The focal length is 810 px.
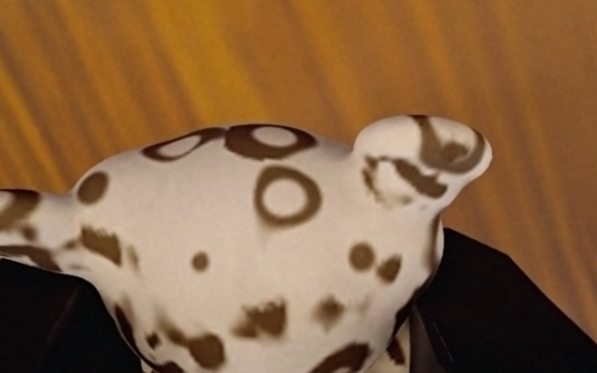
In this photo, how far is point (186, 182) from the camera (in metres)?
0.08

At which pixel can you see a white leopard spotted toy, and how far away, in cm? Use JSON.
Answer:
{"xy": [165, 234], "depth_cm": 7.6}

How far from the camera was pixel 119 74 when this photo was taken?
17.2 centimetres

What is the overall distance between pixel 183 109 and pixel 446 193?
0.10 meters

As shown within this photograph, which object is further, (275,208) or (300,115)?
(300,115)

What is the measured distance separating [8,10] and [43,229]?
106 millimetres

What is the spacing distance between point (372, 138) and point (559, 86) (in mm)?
112

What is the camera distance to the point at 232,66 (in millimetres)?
171

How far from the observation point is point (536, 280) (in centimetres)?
18.9

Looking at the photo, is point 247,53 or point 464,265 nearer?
point 464,265

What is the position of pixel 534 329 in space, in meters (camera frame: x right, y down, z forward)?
(0.022, 0.013, 0.076)

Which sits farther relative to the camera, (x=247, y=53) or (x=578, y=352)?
(x=247, y=53)

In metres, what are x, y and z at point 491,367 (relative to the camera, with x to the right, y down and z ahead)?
(0.017, 0.016, 0.069)

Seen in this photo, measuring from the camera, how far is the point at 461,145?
0.07 m

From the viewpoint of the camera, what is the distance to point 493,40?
0.17m

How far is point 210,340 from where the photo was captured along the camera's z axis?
0.07 meters

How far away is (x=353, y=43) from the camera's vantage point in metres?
0.17
